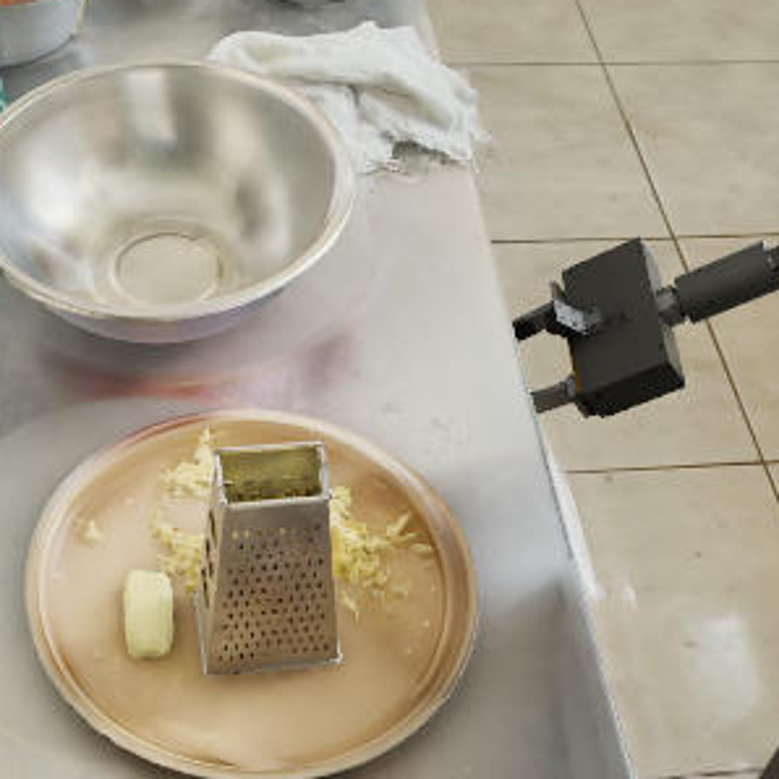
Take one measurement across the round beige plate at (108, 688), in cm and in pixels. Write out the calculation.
Actual size ≈ 28.2 cm
Opposite edges: (26, 597), (478, 597)
Size in pixels = 478 − 26 = 452 px
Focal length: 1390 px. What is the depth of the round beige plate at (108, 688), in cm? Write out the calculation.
Distance from the camera = focal length × actual size / size in pixels = 1390 × 28.2 / 452 = 86.7 cm
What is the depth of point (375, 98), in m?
1.17
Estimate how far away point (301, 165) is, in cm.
106.9
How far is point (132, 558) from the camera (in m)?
0.90
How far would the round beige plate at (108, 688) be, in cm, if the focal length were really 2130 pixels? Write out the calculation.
Distance from the camera = focal length × actual size / size in pixels = 2130 × 28.2 / 452 = 132.9 cm
